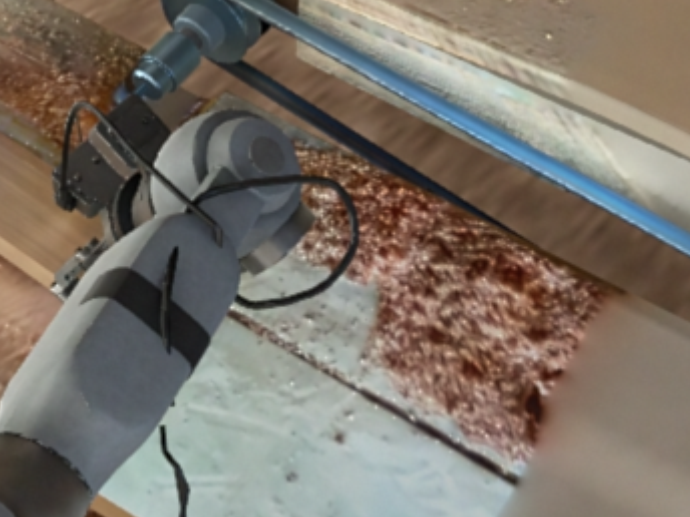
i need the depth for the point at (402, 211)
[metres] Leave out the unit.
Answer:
1.39
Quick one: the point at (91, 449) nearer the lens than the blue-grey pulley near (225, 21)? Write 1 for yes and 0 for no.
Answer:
1
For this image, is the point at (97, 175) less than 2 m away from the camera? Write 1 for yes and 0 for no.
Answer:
1
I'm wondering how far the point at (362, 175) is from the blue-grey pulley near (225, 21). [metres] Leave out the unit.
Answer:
0.20
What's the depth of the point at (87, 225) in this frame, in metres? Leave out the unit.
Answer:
1.35
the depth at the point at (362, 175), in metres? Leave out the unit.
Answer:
1.41
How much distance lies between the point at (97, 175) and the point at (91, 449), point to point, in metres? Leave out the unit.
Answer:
0.34
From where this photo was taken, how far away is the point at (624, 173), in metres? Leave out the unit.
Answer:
1.39
